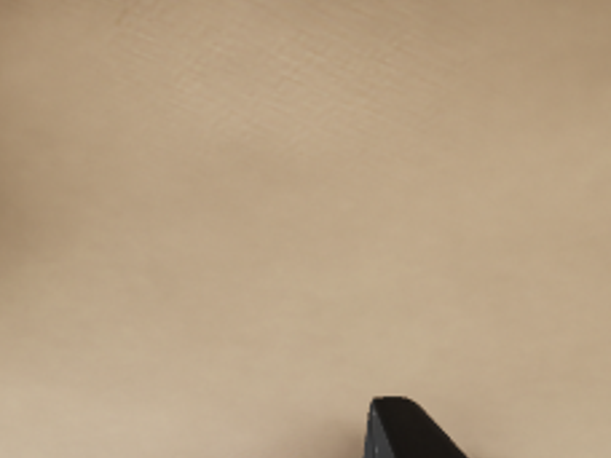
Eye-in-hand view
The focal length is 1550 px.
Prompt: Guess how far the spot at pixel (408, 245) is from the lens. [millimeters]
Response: about 184 millimetres

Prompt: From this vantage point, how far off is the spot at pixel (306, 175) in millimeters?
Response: about 175 millimetres

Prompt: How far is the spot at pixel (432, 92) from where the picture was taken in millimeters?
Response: about 164 millimetres

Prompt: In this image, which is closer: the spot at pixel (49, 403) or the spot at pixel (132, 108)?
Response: the spot at pixel (132, 108)

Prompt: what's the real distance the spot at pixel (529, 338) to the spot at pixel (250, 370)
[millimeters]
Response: about 36 millimetres

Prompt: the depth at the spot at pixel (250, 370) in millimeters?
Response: about 206 millimetres

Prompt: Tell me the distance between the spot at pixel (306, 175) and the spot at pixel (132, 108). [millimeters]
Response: about 21 millimetres

